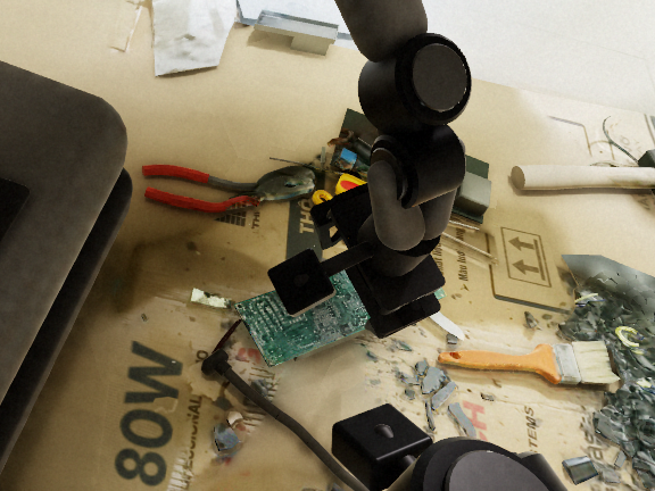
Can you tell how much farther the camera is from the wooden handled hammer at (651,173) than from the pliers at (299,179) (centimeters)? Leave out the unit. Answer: 19.3
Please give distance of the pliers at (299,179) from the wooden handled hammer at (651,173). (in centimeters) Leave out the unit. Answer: 50.1
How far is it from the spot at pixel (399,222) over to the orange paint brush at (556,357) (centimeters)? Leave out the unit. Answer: 34.2
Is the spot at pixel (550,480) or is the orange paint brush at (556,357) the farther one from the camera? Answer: orange paint brush at (556,357)
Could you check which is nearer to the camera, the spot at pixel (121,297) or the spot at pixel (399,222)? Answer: spot at pixel (399,222)
